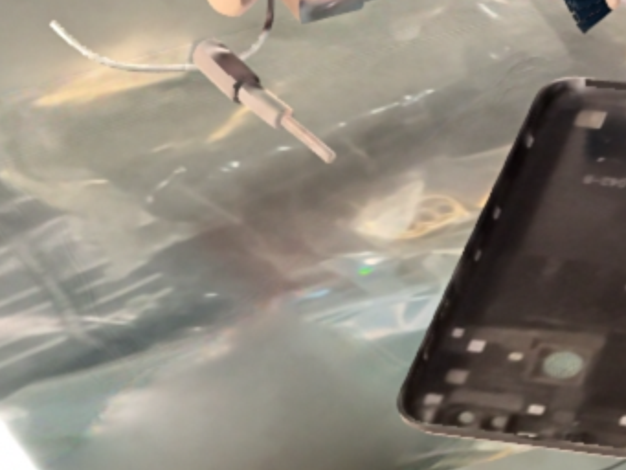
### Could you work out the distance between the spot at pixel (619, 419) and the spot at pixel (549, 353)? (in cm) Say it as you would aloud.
Three centimetres

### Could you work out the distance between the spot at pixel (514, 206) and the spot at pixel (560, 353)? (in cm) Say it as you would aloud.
Six centimetres

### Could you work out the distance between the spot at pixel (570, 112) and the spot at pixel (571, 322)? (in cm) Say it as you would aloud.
Nine centimetres

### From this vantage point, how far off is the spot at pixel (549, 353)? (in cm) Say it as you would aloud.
One hundred ten centimetres

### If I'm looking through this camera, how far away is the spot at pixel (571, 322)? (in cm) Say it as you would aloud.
One hundred eleven centimetres

